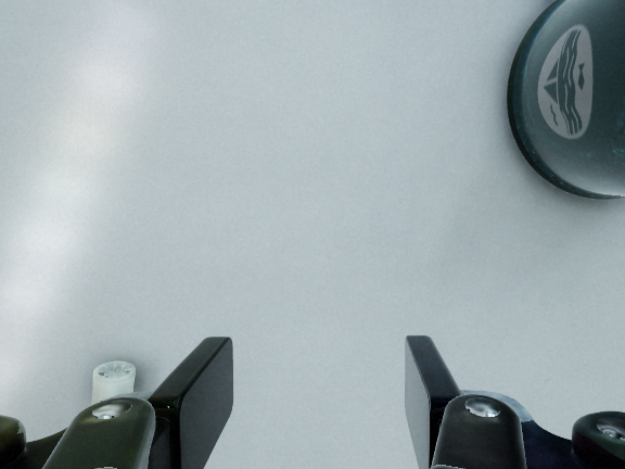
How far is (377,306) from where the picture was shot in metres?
0.227

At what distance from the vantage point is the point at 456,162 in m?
0.211

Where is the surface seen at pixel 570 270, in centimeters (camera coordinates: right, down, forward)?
(13.8, 1.9, 21.6)

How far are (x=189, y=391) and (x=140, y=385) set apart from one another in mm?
181

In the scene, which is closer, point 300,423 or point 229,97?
point 229,97

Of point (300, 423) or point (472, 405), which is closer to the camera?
point (472, 405)

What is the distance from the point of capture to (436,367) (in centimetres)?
8.9

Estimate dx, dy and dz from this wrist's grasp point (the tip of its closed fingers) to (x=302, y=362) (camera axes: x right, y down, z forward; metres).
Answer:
(-0.007, 0.033, 0.117)

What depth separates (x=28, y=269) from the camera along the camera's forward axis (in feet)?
0.776

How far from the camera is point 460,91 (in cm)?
20.5

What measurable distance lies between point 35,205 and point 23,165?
0.021 meters

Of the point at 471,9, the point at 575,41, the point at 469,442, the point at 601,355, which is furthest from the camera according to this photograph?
the point at 601,355

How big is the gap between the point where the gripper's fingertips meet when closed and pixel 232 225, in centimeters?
12.3

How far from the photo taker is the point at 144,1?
21.0cm

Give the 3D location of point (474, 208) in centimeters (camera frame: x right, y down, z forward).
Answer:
(8.5, -1.3, 21.4)

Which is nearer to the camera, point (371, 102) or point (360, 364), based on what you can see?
point (371, 102)

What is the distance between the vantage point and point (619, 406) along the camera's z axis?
226 millimetres

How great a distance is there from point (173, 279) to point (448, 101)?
16.9cm

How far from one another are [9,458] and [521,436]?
76 mm

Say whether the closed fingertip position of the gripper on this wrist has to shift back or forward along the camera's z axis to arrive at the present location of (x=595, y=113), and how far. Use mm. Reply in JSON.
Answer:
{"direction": "forward", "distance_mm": 21}

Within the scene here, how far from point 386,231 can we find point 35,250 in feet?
0.602

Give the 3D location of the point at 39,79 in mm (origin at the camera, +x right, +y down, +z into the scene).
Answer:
(-132, -76, 220)

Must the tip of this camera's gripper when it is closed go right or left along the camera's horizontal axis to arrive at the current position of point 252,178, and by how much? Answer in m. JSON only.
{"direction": "left", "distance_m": 0.032}

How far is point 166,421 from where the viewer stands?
79 millimetres

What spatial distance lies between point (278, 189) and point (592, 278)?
0.570 ft

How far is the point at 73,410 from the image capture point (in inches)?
9.79

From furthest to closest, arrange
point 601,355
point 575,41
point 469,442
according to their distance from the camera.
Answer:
point 601,355, point 575,41, point 469,442
